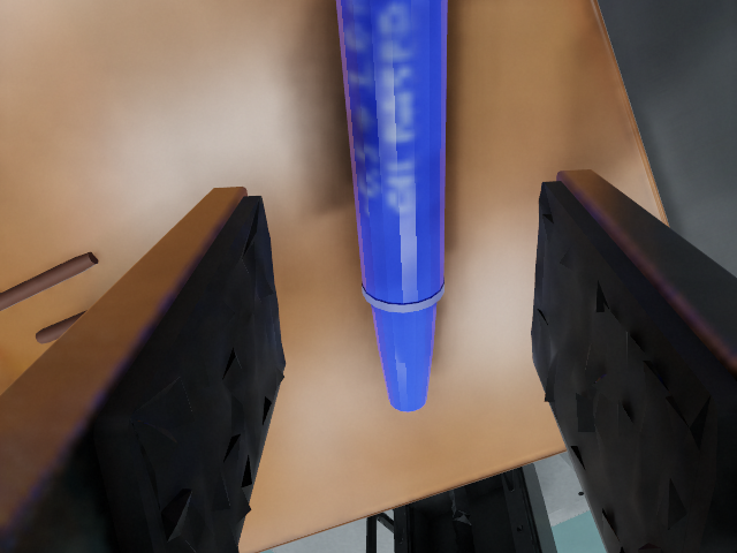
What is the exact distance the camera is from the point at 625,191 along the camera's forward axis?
3.91 inches

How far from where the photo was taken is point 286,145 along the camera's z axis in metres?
0.096

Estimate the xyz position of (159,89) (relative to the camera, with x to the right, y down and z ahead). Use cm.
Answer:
(-3.0, -2.7, 9.2)

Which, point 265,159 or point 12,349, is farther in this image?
point 12,349

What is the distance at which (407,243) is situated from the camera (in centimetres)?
8.9

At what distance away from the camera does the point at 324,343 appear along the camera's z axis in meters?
0.116

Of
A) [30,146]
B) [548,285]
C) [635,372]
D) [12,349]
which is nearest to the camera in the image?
[635,372]

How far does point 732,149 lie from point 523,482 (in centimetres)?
51.4

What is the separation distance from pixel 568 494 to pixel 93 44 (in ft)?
2.280

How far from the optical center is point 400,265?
9.1cm

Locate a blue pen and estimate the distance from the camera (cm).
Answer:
(380,95), 7.8 cm

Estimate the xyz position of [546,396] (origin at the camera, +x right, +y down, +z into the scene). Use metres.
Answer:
(0.020, 0.013, 0.072)

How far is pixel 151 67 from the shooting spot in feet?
0.296

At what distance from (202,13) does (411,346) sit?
0.185 ft

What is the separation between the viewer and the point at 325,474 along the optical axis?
13.5cm

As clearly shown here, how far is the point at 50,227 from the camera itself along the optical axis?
4.10 inches

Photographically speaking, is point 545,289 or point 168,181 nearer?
point 545,289

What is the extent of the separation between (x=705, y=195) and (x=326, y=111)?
0.213 ft
